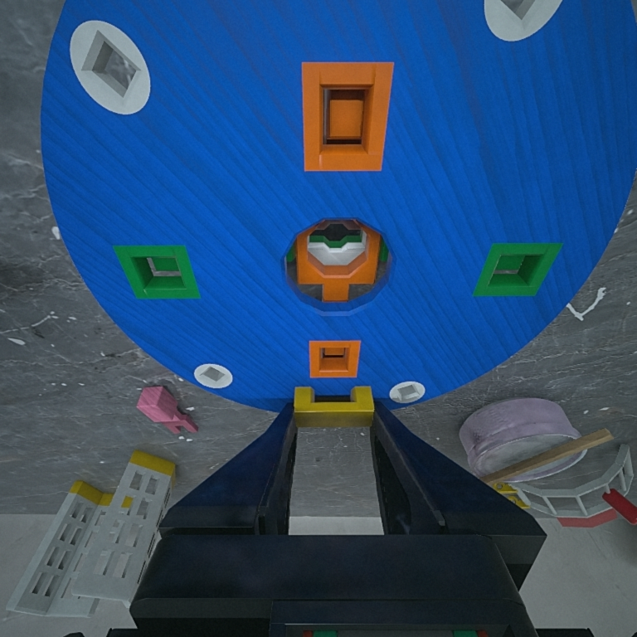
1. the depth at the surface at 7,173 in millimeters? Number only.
140
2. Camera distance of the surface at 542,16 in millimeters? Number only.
64
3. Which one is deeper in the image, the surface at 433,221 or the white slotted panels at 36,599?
white slotted panels at 36,599
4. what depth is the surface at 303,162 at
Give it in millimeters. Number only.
81
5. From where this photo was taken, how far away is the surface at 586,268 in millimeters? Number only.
102
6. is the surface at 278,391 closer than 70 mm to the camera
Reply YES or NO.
NO
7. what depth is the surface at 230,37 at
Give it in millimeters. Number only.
65
